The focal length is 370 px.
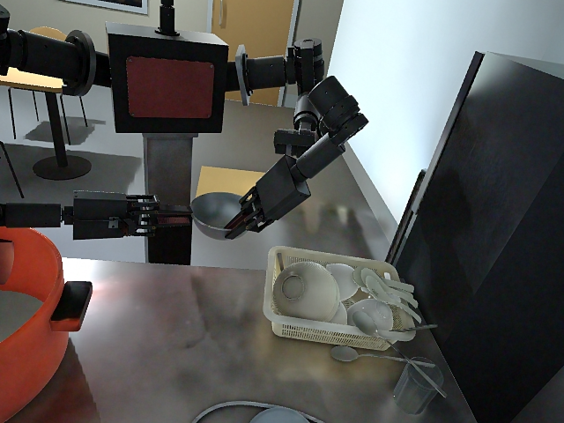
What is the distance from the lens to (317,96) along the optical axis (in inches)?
24.79

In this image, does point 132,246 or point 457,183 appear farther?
point 132,246

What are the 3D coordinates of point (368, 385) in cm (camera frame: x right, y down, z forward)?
(20.5, 41.1, 87.2)

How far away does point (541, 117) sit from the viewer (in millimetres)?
744

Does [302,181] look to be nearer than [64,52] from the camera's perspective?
Yes

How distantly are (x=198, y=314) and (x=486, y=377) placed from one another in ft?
2.937

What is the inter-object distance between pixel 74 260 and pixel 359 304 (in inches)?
31.62

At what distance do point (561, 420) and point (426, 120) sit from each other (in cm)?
176.2

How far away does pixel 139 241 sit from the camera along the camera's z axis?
231.8 centimetres

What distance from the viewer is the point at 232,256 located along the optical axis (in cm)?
235.3

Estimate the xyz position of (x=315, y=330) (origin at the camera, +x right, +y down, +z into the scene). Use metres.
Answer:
(0.086, 0.304, 0.940)

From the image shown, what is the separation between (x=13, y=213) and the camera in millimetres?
656

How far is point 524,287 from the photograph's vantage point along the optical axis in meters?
0.907

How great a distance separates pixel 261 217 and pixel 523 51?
162.5 centimetres

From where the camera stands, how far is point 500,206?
836 millimetres

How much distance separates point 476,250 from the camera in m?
0.906
